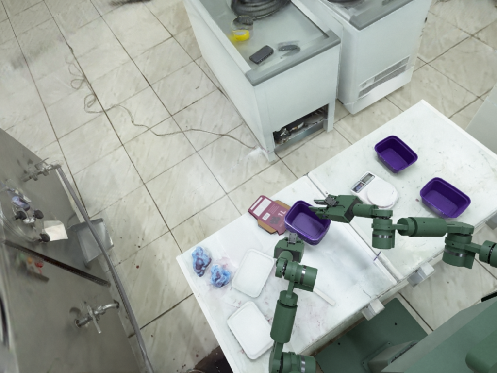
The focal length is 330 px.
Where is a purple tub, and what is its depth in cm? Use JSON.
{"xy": [455, 203], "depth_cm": 138.3}
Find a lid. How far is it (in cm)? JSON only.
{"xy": [248, 334], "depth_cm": 126.8}
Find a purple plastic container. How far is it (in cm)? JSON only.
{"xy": [399, 153], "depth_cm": 153.2}
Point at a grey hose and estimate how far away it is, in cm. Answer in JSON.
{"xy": [141, 342], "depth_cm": 175.8}
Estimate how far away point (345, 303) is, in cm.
128.0
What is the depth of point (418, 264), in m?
1.302
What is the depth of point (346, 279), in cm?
132.0
